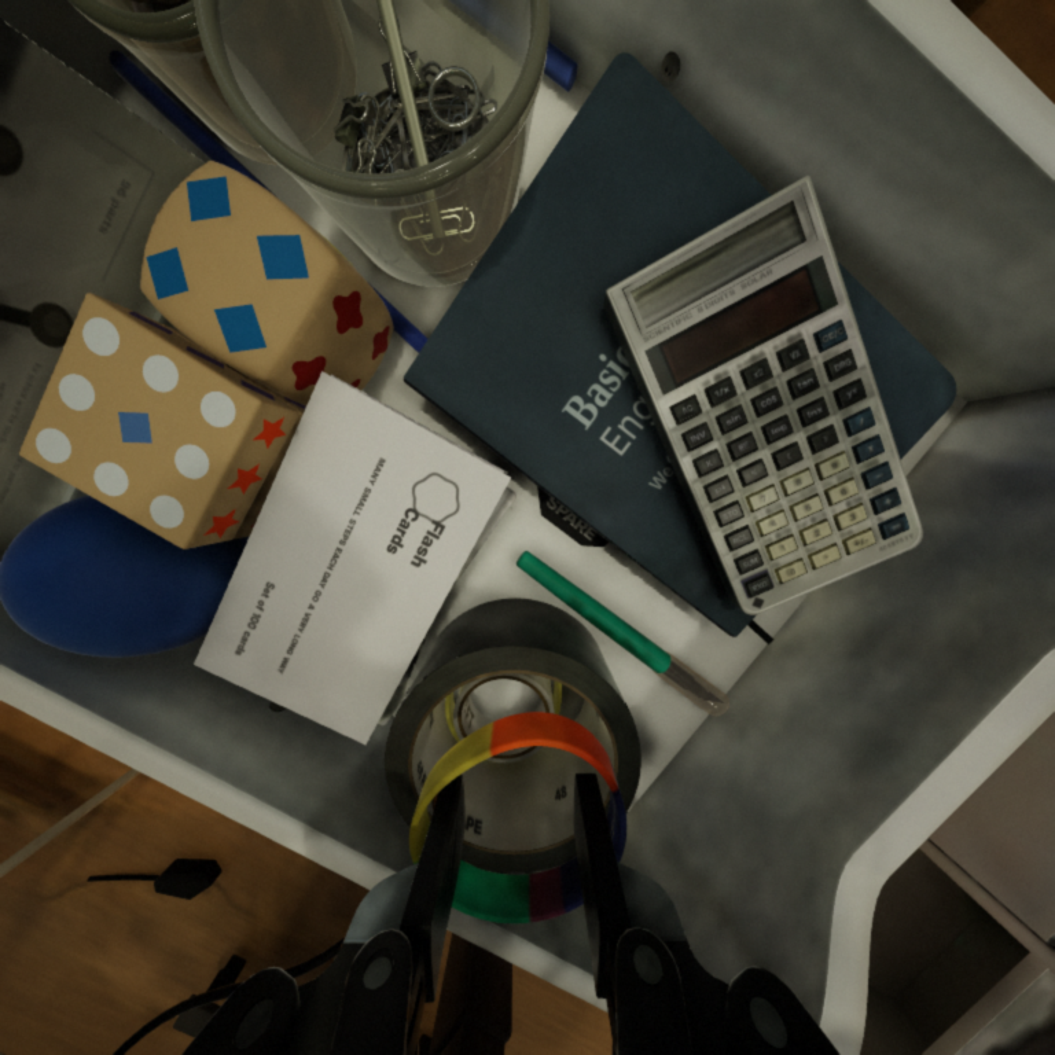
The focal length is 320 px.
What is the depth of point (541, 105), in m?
0.13
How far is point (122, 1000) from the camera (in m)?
0.83
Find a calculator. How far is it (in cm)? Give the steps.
Pixel: (783, 469)
Opposite edges: (703, 233), (848, 575)
Size in pixels = √((848 - 703)² + (575 - 233)²) = 371 px
Actual size ≈ 13.3 cm
Distance = focal length · actual size / size in pixels = 320 · 13.3 / 371 = 11.5 cm
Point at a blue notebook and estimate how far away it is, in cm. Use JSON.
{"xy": [558, 245], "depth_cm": 11.7}
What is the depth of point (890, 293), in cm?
13.3
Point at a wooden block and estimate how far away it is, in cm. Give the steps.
Pixel: (205, 238)
Opposite edges: (217, 357), (314, 228)
Size in pixels = √((314 - 217)² + (357 - 228)²) = 161 px
Actual size ≈ 4.9 cm
Distance = focal length · actual size / size in pixels = 320 · 4.9 / 161 = 9.7 cm
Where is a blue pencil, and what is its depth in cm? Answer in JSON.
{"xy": [210, 146], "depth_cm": 12.9}
